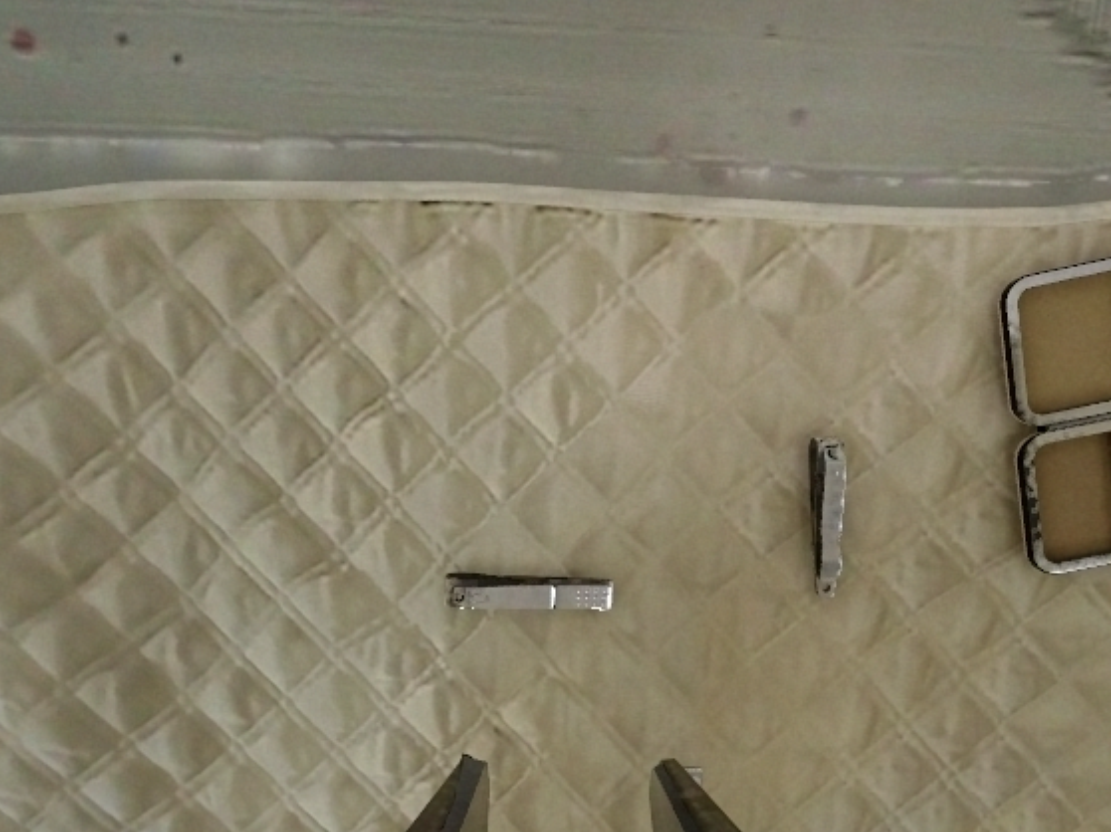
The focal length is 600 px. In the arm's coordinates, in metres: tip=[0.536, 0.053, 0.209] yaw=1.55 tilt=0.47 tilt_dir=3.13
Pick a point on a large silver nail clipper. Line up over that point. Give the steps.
Large silver nail clipper: at (518, 594)
Spot straight below the gripper: (558, 547)
Error right in the picture ≈ -0.017 m
Error up in the picture ≈ -0.017 m
Picture right, in the arm's axes = (cos(yaw), sin(yaw)) = (cos(1.55), sin(1.55)) = (0.021, 1.000)
Picture up, in the arm's axes = (-sin(yaw), cos(yaw)) = (-1.000, 0.021)
Move = error right · picture right + error up · picture up = -0.017 · (0.021, 1.000) + (-0.017) · (-1.000, 0.021) = (0.017, -0.017) m
New position = tip + move = (0.536, 0.053) + (0.017, -0.017) = (0.553, 0.036) m
Distance to move = √(0.017² + (-0.017)²) = 0.024 m
Lined up to begin with (within 0.02 m)? 0.024 ≥ 0.02, so no
